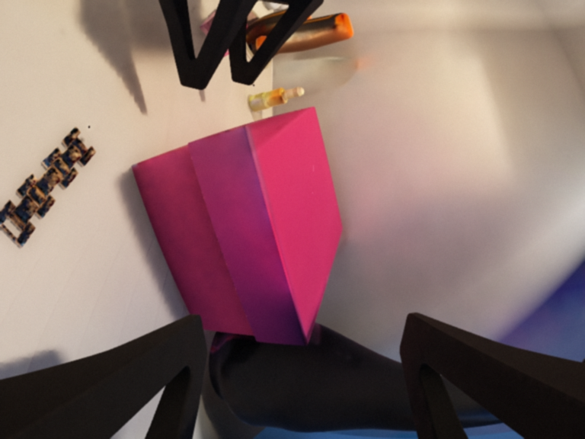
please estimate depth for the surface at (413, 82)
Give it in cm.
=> Maybe 25.0 centimetres.
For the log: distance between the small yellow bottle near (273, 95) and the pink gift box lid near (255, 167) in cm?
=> Approximately 16.4 centimetres.
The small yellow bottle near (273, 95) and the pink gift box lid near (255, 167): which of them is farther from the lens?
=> It's the small yellow bottle.
